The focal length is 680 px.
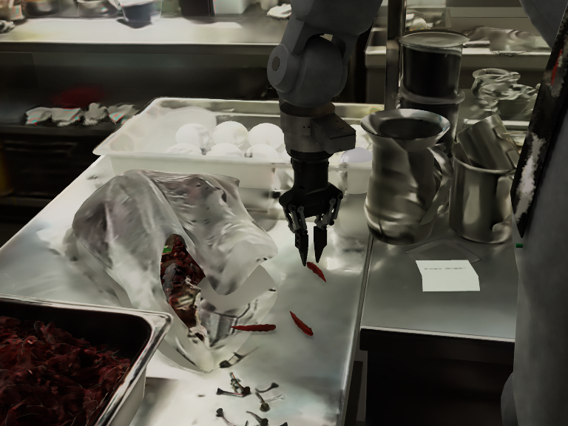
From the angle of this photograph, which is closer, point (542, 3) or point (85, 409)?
point (542, 3)

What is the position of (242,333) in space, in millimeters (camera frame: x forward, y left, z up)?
(907, 55, -162)

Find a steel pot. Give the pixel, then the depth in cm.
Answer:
(407, 193), 104.7 cm

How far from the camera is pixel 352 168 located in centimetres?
124.1

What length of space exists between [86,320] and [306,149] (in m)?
0.35

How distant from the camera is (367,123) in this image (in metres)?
1.08

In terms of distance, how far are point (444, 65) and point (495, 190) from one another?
0.22m

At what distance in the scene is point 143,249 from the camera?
0.87 metres

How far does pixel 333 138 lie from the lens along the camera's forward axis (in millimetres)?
849

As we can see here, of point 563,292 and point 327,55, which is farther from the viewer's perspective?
point 327,55

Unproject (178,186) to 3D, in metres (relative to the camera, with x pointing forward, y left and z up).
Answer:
(1.011, 0.157, 0.040)

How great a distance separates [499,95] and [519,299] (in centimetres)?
81.3

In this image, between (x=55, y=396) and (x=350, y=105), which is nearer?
(x=55, y=396)

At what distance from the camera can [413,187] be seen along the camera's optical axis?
104.7cm

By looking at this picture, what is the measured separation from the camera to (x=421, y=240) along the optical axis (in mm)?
1096

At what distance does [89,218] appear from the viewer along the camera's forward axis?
3.389ft

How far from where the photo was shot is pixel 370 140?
1.42 m

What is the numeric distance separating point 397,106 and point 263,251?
41.0cm
